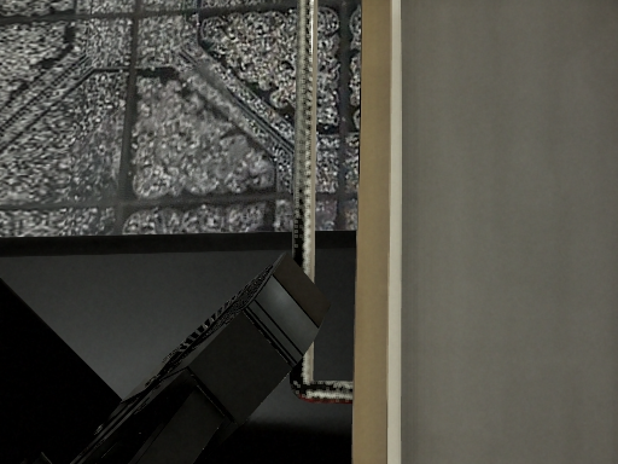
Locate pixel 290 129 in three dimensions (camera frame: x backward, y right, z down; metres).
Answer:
(-1.656, -0.026, -0.143)

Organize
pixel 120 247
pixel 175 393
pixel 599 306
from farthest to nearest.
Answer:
1. pixel 120 247
2. pixel 599 306
3. pixel 175 393

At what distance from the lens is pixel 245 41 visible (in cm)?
172.3

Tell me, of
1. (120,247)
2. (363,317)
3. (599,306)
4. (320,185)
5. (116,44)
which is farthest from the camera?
(116,44)

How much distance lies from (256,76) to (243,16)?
0.11 meters

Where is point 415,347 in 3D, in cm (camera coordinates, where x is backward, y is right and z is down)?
(-54.9, 5.0, 5.3)

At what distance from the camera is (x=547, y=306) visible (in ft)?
1.80

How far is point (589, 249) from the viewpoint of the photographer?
0.56m

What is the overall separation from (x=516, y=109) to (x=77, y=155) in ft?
3.85

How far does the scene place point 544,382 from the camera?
0.54m

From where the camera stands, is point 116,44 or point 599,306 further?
point 116,44

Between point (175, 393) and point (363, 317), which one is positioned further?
point (363, 317)

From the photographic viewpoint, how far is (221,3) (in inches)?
69.09

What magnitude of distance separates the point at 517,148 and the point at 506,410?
0.431 feet

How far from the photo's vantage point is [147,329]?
51.42 inches

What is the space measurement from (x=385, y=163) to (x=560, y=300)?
0.14 meters

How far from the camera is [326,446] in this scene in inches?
48.72

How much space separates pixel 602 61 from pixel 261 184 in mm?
1054

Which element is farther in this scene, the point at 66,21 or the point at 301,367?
the point at 66,21

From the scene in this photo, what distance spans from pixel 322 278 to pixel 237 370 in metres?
0.92

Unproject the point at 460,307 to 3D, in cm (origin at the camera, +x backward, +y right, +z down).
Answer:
(-55.4, 7.1, 3.5)

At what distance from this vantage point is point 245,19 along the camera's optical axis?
173.8cm

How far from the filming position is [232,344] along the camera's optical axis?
15.31 inches
